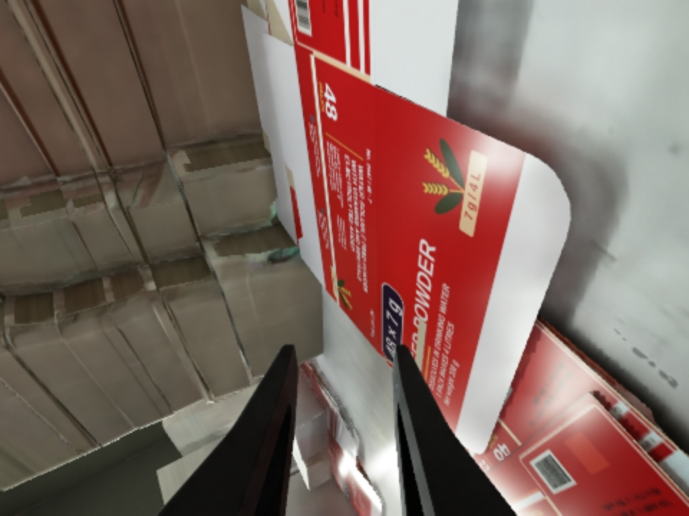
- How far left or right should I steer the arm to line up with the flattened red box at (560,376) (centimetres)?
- Right by 9.5cm.
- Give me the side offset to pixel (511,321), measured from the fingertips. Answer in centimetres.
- Right by 7.6cm.
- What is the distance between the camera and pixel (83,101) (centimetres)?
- 36.2cm.
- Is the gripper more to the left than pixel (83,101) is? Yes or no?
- No.
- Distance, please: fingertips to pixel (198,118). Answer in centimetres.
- 37.9cm.
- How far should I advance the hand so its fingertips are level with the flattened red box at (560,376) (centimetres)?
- 3.3cm.
